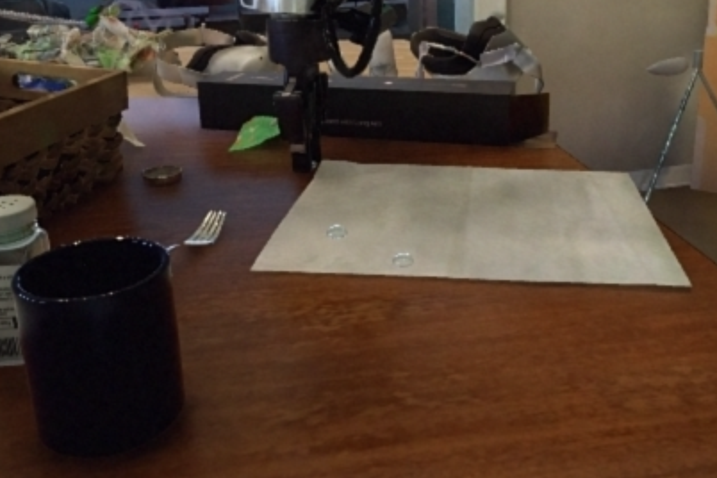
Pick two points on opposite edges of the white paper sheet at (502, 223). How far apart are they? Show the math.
True span ≈ 35.0 cm
Edges: (287, 215), (659, 229)
Apparent span = √((659 - 287)² + (229 - 215)²) = 372 px
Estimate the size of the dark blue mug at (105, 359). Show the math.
True span ≈ 12.1 cm
Edges: (85, 241), (121, 452)
Apparent span = √((121 - 85)² + (452 - 241)²) = 214 px
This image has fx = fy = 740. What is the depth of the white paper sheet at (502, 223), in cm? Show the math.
Depth = focal length · true span / apparent span = 740 · 35.0 / 372 = 69.6 cm
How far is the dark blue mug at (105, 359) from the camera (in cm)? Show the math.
Depth = focal length · true span / apparent span = 740 · 12.1 / 214 = 41.8 cm
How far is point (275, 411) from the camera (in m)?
0.436
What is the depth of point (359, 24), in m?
0.759
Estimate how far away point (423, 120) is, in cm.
95.8
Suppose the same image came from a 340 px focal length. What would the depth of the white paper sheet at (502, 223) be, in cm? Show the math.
Depth = focal length · true span / apparent span = 340 · 35.0 / 372 = 32.0 cm
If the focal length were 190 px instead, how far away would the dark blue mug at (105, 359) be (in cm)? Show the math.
Depth = focal length · true span / apparent span = 190 · 12.1 / 214 = 10.7 cm
